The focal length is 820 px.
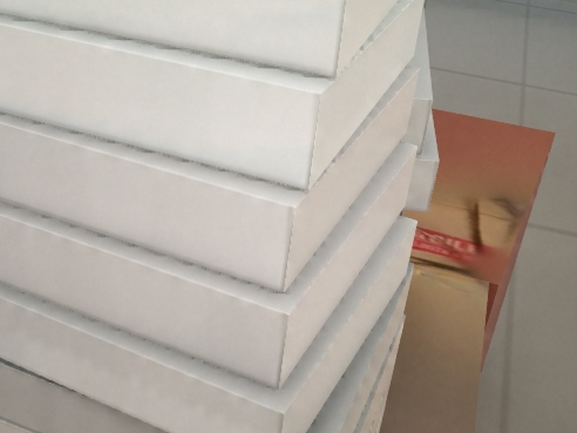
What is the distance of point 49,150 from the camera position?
35.7 centimetres

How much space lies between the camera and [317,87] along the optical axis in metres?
0.311

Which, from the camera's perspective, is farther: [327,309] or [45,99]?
[327,309]

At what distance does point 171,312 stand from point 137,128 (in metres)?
0.082

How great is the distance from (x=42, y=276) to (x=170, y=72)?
126 mm

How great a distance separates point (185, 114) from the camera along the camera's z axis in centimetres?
33.2

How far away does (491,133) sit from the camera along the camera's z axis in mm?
1130

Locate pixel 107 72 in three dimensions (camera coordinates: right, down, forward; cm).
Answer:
(-7.4, -5.9, 33.6)

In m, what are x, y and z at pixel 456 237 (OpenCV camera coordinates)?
(0.184, 0.023, 0.903)

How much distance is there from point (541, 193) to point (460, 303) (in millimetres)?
1223

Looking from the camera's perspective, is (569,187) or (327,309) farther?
(569,187)

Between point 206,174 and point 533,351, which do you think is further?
point 533,351

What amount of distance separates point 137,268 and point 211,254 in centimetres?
3.5

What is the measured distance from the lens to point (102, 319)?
38.3 centimetres

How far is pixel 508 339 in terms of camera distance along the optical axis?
1482mm

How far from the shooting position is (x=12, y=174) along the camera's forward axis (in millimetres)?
373

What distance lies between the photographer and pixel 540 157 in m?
1.083
